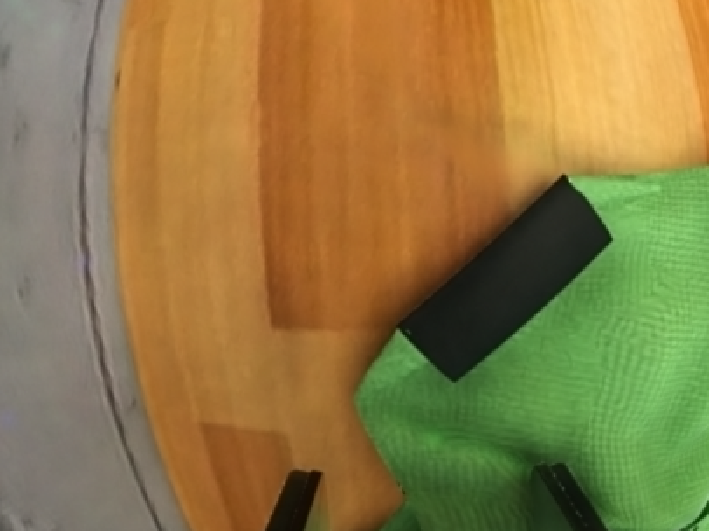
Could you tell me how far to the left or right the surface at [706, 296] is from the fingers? right by 7.0 cm
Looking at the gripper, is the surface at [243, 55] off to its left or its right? left
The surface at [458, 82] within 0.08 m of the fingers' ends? no
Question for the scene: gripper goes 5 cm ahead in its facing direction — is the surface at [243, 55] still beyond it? no
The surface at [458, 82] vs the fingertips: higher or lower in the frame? higher
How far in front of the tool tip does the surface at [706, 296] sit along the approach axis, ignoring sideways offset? approx. 0.5 cm
